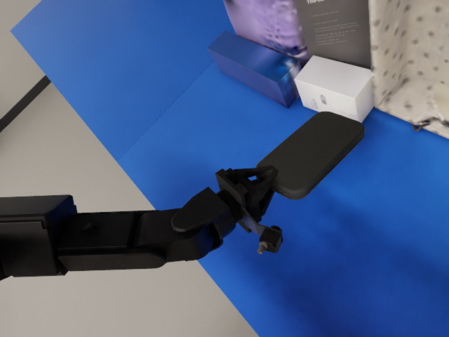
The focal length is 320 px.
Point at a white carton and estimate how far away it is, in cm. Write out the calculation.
Pixel: (332, 88)
Edge pixels: (294, 78), (373, 97)
Span in pixels = √((373 − 294)² + (97 − 78)²) = 81 px
True span ≈ 15.6 cm
Depth = focal length × true span / span in pixels = 320 × 15.6 / 81 = 61.6 cm
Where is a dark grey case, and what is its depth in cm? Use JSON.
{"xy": [332, 144], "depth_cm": 53.8}
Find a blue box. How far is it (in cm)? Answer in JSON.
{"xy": [280, 75], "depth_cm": 67.4}
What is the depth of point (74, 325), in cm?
163.4
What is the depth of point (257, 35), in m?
0.75
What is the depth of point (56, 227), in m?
0.45
